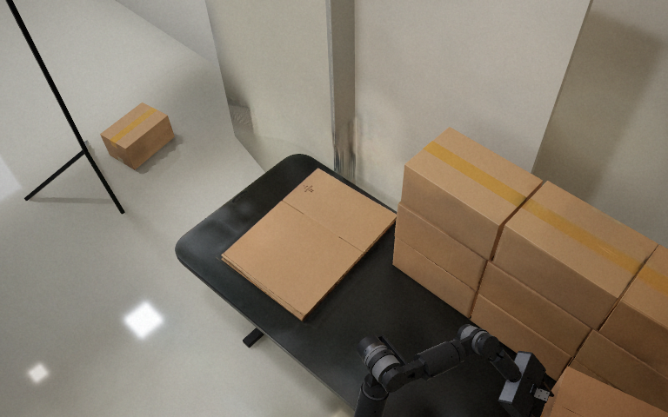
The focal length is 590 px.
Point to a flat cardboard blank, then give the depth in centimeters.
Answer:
(250,277), 230.2 centimeters

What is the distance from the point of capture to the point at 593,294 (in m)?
1.628

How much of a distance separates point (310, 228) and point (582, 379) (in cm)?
119.5

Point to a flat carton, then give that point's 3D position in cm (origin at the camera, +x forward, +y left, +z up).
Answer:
(322, 214), at (247.9, 5.0, -2.4)

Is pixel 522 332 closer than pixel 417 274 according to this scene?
Yes

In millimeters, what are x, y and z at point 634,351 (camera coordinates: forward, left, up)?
(1657, -848, -404)

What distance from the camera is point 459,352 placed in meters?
1.465

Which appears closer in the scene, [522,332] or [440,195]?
[440,195]

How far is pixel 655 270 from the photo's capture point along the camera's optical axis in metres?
1.620

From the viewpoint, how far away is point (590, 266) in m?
1.633

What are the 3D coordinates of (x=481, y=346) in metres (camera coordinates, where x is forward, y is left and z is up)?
(1.477, -0.371, -0.347)

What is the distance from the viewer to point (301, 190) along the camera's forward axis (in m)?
2.565

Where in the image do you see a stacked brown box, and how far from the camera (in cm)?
(531, 306), 187.6 cm

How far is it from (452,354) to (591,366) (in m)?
0.654

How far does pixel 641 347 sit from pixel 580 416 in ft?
0.893

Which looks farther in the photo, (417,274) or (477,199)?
(417,274)

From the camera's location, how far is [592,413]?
155.3 centimetres

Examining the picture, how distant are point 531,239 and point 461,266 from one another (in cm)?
35.9

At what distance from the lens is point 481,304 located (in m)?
2.073

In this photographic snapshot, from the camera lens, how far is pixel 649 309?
60.84 inches
